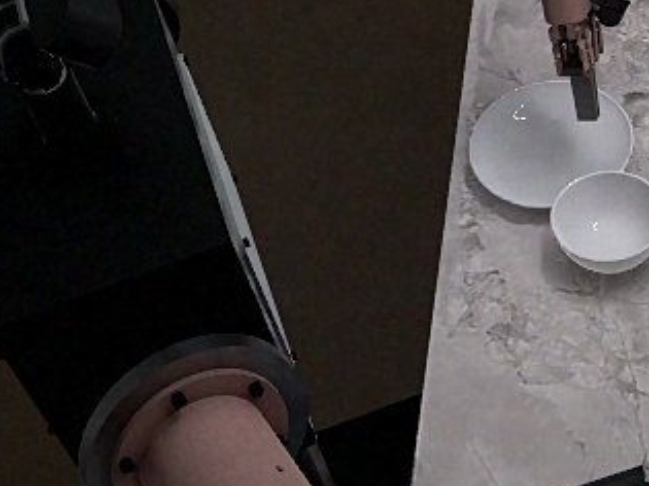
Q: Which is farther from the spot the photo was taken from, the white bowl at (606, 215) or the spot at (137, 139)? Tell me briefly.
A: I'd go with the white bowl at (606, 215).
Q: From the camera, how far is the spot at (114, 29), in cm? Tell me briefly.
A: Estimated at 102.1cm.
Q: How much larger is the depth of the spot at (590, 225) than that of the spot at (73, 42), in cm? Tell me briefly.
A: Looks like 65.5cm.
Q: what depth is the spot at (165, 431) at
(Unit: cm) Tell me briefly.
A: Somewhere near 107.0cm.
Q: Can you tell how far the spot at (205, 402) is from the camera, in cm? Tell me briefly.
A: The depth is 107.8cm.
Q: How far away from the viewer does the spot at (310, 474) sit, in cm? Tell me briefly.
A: About 148.9cm from the camera.
